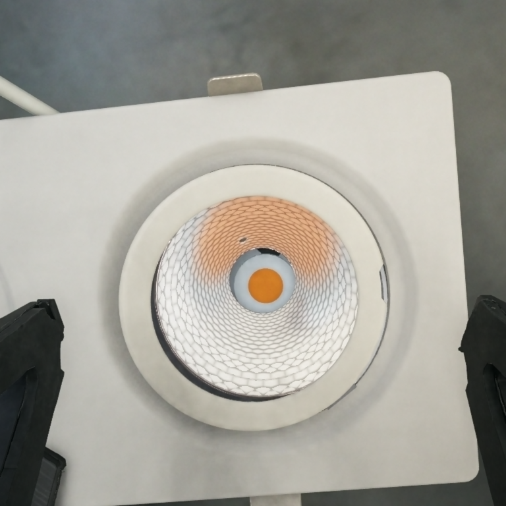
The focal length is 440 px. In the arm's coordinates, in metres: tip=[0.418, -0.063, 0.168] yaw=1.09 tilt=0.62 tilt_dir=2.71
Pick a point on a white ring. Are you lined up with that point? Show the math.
White ring: pixel (160, 220)
Going straight down, the gripper lands at: (270, 276)
Gap right in the picture ≈ -0.032 m
Gap up in the picture ≈ 0.023 m
Picture right, in the arm's axes = (cos(yaw), sin(yaw)) = (cos(1.09), sin(1.09)) = (0.462, 0.887)
Picture up, in the arm's axes = (-sin(yaw), cos(yaw)) = (-0.887, 0.462)
Move = gap right × picture right + gap up × picture up = -0.032 × (0.462, 0.887) + 0.023 × (-0.887, 0.462) = (-0.035, -0.018) m
Target = tip + move = (0.418, -0.063) + (-0.035, -0.018) = (0.383, -0.081) m
Length of the move = √((-0.035)² + (-0.018)²) = 0.039 m
Lined up (within 0.02 m)? 0.039 ≥ 0.02, so no
